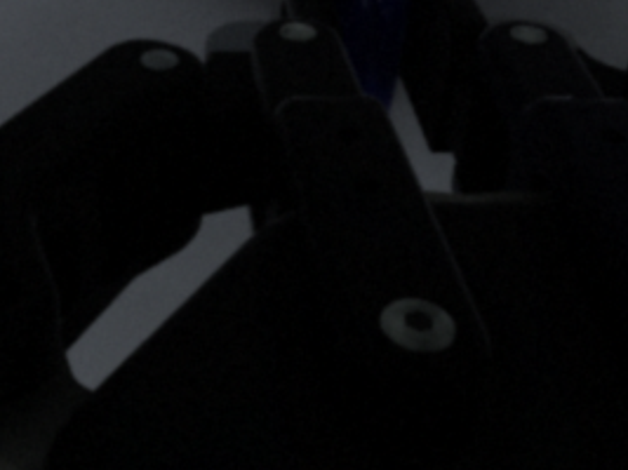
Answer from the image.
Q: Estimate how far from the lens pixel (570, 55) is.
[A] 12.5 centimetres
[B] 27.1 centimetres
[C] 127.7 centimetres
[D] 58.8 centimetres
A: A
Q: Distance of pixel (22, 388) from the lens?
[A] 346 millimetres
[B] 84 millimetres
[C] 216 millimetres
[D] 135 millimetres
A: B
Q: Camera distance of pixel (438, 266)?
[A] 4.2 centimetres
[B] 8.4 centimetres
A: B
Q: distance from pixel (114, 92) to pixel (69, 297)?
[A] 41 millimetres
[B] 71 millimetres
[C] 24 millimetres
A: C
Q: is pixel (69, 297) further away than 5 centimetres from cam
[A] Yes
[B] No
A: A
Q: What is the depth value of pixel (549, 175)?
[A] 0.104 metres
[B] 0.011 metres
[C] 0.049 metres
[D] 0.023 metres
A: A
